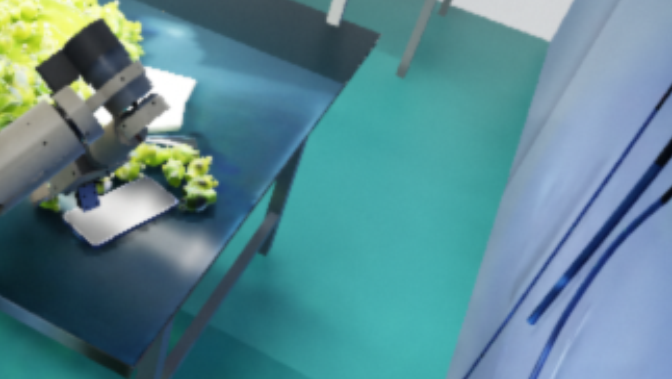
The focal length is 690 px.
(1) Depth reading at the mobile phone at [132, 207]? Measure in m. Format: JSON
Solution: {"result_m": 1.0}
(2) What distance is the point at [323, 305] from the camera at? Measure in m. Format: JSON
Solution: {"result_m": 2.0}
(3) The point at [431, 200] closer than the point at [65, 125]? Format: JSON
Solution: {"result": false}
